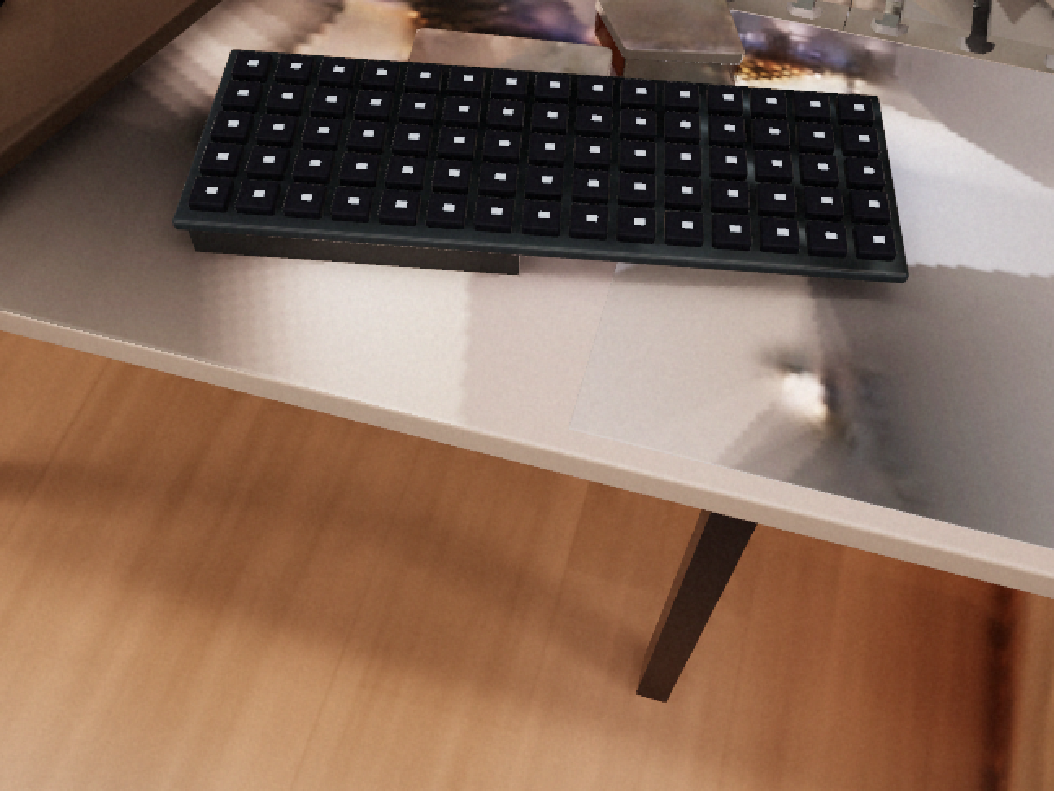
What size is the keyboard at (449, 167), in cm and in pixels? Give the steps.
True span: about 27.9 cm
Opposite edges: (197, 149), (895, 200)
Apparent span = sqrt((895 - 197)^2 + (200 - 149)^2) = 700 px
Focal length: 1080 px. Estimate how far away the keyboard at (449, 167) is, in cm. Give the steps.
Distance from the camera = focal length * true span / apparent span = 1080 * 27.9 / 700 = 43.0 cm
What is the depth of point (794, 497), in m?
0.385
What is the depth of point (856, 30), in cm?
51.8
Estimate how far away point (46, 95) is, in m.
0.442
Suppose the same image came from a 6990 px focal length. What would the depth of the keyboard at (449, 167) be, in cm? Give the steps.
Distance from the camera = focal length * true span / apparent span = 6990 * 27.9 / 700 = 278.6 cm
